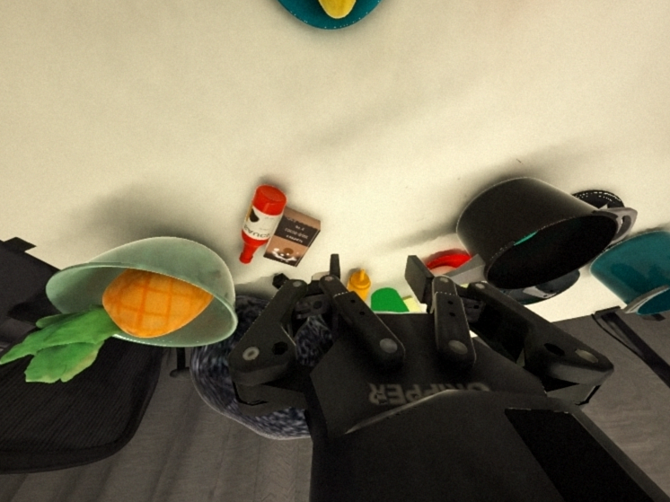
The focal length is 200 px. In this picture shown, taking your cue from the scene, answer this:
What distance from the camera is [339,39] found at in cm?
14.9

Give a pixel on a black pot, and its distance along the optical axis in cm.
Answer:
(533,262), 25.6 cm

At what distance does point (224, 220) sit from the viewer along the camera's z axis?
252 millimetres

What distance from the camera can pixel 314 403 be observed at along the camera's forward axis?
0.063 metres

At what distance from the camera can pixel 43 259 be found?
277 mm

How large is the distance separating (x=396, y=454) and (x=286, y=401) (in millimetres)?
50

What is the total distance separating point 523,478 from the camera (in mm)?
29

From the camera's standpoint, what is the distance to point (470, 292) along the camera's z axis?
11.8 cm

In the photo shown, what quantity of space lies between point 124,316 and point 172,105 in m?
0.189

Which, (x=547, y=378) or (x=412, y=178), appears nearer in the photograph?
(x=547, y=378)

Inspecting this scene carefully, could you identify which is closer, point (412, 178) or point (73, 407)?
point (412, 178)

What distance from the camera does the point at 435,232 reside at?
28.5 cm

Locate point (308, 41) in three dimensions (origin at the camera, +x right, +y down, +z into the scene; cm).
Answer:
(-1.9, -15.4, 14.9)

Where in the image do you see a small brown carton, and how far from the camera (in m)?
(287, 235), 0.248 m

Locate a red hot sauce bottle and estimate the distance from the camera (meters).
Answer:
(256,230), 0.224 meters

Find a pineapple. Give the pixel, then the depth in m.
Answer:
(144, 293), 0.188 m

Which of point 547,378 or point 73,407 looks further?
point 73,407

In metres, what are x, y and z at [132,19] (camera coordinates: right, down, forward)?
(-0.135, -0.155, 0.138)

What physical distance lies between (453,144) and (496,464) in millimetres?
243

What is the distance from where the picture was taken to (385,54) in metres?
0.156
